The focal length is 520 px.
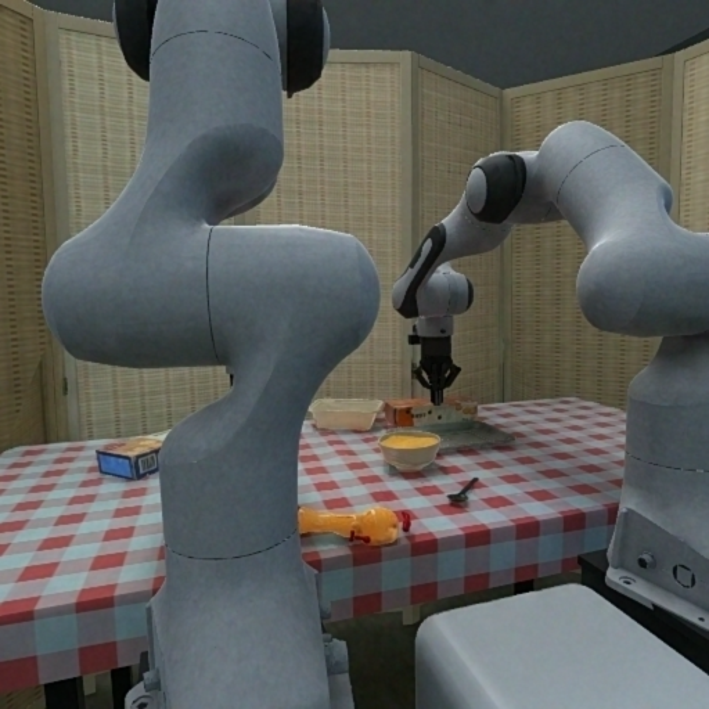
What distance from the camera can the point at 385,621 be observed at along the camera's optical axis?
5.535 feet

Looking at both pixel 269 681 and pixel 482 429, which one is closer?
pixel 269 681

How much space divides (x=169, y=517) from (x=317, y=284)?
0.21 metres

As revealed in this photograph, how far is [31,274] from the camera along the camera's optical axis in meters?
1.22

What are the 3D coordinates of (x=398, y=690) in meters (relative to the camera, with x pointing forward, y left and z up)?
(1.394, -0.116, -0.894)

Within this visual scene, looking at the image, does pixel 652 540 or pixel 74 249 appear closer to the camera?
pixel 74 249

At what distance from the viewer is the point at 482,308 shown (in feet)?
5.87

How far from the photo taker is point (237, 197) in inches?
17.34

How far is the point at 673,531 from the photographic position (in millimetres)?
544

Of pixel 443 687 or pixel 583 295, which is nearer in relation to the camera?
pixel 443 687

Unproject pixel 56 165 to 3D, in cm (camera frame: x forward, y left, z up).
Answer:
(125.0, 71.2, 45.1)

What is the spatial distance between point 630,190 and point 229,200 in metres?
0.45

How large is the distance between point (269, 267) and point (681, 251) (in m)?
0.41

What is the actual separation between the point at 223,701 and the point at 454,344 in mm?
1449

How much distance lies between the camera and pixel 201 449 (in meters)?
0.38

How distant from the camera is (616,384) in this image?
171.2cm

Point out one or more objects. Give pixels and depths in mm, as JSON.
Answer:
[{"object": "beige bowl", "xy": [403, 457], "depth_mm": 946}, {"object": "beige food container", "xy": [334, 420], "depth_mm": 1282}, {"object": "orange rubber chicken", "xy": [353, 528], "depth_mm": 689}]

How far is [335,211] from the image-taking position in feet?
4.92
